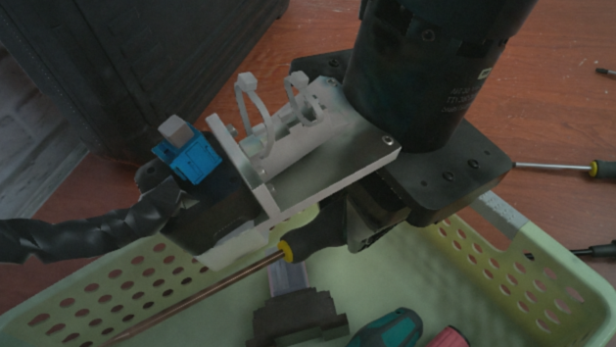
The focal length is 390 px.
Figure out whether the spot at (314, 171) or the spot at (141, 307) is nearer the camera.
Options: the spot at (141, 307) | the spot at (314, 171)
the spot at (314, 171)

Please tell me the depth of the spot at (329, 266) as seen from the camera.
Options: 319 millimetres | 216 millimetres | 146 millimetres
319 millimetres

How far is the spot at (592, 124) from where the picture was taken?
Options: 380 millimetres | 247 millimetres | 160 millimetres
380 millimetres

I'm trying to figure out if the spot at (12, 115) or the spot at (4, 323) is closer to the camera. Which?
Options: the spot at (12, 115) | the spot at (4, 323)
the spot at (4, 323)

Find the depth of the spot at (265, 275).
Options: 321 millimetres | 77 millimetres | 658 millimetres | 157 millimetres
321 millimetres

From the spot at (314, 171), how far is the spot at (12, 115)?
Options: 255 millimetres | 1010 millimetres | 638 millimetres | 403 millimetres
403 millimetres

